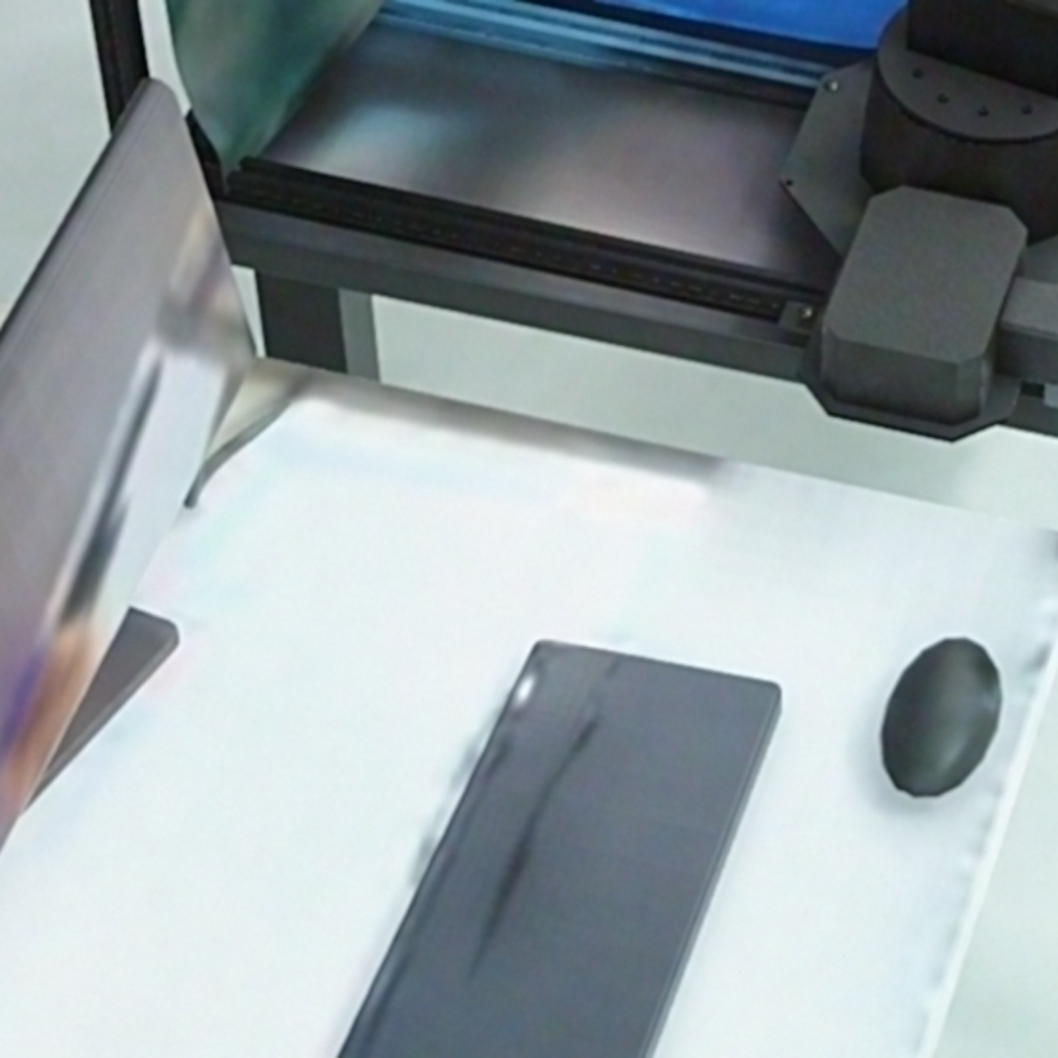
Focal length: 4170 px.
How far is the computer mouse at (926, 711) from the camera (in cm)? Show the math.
True span: about 5.4 cm
Endpoints: (891, 693), (991, 744)
Span in pixels = sqrt((991 - 891)^2 + (744 - 693)^2) = 112 px
Depth = focal length * true span / span in pixels = 4170 * 5.4 / 112 = 201.1 cm
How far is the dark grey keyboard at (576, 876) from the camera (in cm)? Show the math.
True span: about 13.0 cm
Endpoints: (446, 828), (703, 924)
Span in pixels = sqrt((703 - 446)^2 + (924 - 828)^2) = 274 px
Depth = focal length * true span / span in pixels = 4170 * 13.0 / 274 = 197.8 cm
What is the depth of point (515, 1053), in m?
1.84
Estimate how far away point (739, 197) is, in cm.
221.8
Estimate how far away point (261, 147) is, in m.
2.22
